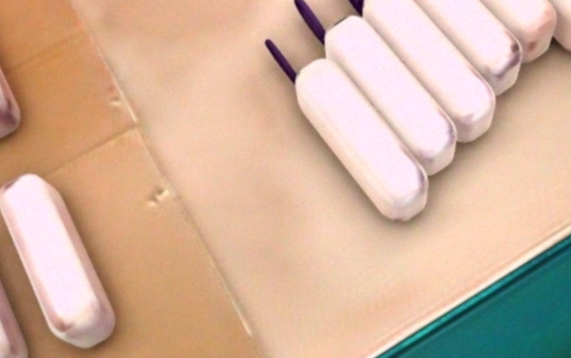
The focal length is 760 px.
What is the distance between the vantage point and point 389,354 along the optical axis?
434 millimetres

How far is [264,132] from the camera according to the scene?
48.6cm

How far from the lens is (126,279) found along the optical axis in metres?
0.460

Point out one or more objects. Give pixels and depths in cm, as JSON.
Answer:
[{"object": "white case", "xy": [470, 100], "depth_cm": 43.6}]

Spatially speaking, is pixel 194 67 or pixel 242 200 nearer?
pixel 242 200

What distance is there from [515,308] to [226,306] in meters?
0.166

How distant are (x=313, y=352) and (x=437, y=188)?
122 millimetres

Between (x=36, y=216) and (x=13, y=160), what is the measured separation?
73 mm

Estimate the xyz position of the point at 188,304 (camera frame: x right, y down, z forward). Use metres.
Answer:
(-0.057, 0.074, 0.450)

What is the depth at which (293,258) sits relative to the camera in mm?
455

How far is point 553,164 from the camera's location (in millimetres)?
455

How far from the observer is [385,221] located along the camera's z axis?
45.6cm

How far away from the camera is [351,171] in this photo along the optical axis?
1.499 ft

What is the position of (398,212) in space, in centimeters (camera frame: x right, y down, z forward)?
(6.5, 1.9, 43.6)

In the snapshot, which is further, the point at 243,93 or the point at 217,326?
the point at 243,93

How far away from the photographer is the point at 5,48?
20.79 inches

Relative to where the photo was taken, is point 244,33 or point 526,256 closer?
point 526,256

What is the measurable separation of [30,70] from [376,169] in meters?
0.252
